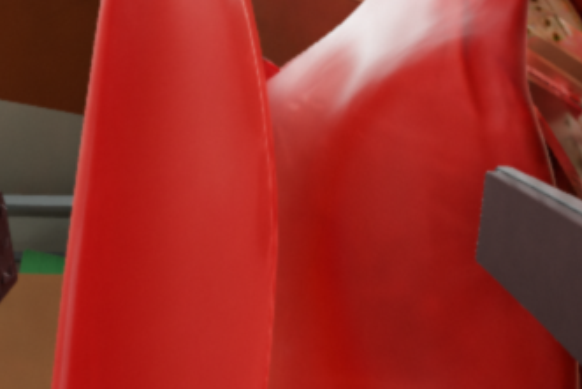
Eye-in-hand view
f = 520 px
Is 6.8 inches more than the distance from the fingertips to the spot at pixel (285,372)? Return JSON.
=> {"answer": true}
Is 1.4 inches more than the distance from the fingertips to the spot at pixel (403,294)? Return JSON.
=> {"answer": false}
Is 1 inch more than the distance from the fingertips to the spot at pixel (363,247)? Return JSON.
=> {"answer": false}
